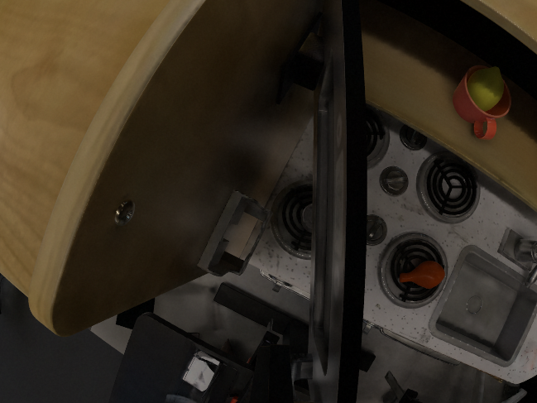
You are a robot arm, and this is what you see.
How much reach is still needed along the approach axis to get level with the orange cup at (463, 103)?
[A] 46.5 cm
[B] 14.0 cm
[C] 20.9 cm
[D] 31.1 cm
C
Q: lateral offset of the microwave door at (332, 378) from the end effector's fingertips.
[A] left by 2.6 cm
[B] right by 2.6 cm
B
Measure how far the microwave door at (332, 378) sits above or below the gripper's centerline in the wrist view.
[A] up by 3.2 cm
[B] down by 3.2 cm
B
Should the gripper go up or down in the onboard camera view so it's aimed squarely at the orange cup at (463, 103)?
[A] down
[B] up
B
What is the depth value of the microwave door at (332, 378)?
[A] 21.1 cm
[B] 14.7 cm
B
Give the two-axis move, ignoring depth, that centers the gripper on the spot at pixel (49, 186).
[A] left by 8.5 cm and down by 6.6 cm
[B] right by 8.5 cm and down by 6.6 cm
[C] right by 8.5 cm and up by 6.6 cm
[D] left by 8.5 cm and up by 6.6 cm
D
